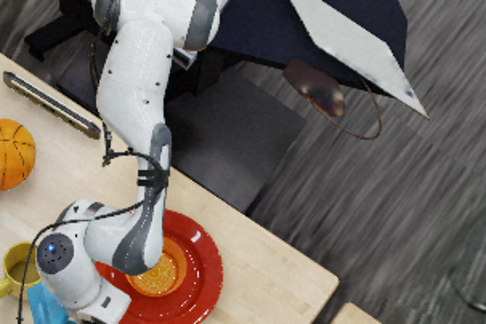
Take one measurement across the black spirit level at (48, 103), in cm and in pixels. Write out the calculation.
Real span ~ 22.5 cm
Edges: (3, 75), (100, 135)
Span in pixels = sqrt((100 - 3)**2 + (135 - 75)**2) = 114 px
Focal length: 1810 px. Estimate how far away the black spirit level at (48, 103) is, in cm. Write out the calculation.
Depth = focal length * real span / span in pixels = 1810 * 22.5 / 114 = 357.2 cm
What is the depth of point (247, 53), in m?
3.679
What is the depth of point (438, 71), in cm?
464.0
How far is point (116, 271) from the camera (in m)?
3.452
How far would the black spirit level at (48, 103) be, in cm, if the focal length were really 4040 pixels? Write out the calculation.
Depth = focal length * real span / span in pixels = 4040 * 22.5 / 114 = 797.4 cm
